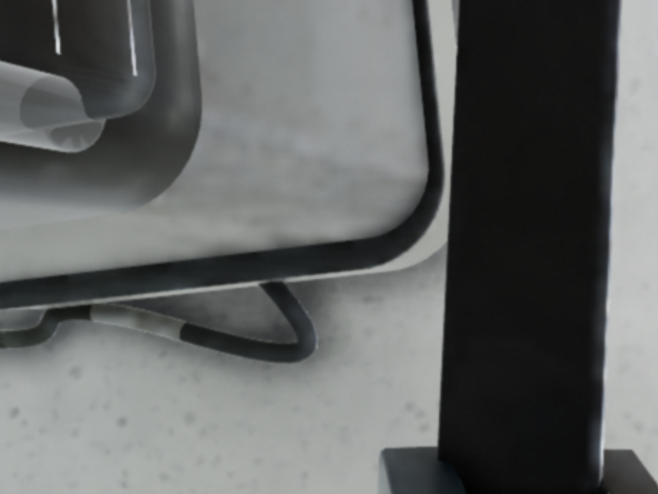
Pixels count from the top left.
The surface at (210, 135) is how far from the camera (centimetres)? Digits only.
28.1

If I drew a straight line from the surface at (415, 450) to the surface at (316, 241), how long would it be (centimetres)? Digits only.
25.4

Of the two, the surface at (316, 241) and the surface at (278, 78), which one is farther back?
surface at (316, 241)

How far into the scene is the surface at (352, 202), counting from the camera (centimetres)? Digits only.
37.0

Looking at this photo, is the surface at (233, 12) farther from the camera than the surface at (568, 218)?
Yes

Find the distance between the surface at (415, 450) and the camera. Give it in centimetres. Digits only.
16.2

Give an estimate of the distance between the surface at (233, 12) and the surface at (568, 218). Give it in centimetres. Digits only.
15.3

